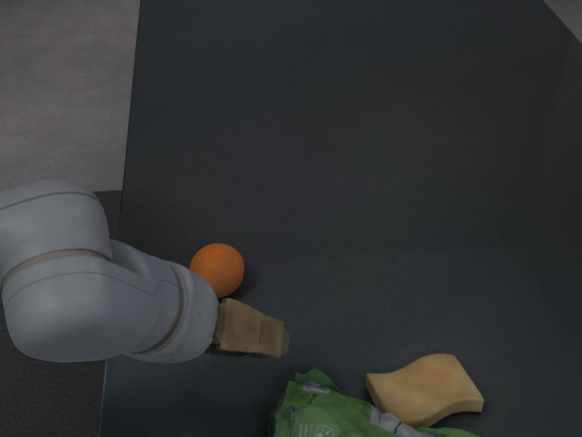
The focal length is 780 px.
how far away is the point at (28,418) from the point at (143,224)
Give it in centimeters. Reply in plain English.
The straight-line distance between the point at (143,224) and the point at (28,418) is 99.7 centimetres.
Based on this photo, what's the distance between the point at (474,37) and the point at (336,235)? Give it in centimeters. Reply in plain English.
Straight-line distance, the point at (474,37) to the point at (336,235): 69.3 centimetres.
Distance of the point at (336,235) from the lens? Give it in centimeters. Reply in plain English.
In this image, the depth of the point at (336,235) is roughly 107.4 centimetres.
Is the point at (143,224) farther from the camera than the point at (474,37), or is it the other way around? Reply in plain English.
Of the point at (143,224) and the point at (474,37), the more distant from the viewpoint is the point at (474,37).
The point at (417,51) and the point at (28,418): which of them is farther from the lens? Reply in plain English.
Between the point at (417,51) and the point at (28,418), the one lying at greater depth is the point at (28,418).
So which is further, the point at (351,410) or the point at (197,233)? Reply in plain English.
Of the point at (351,410) and the point at (197,233), the more remote from the camera is the point at (197,233).
distance the point at (197,233) and the point at (351,410)
Give it in centimeters. Reply in plain English.
Straight-line distance, the point at (197,233) to the point at (351,410): 38.8 centimetres.
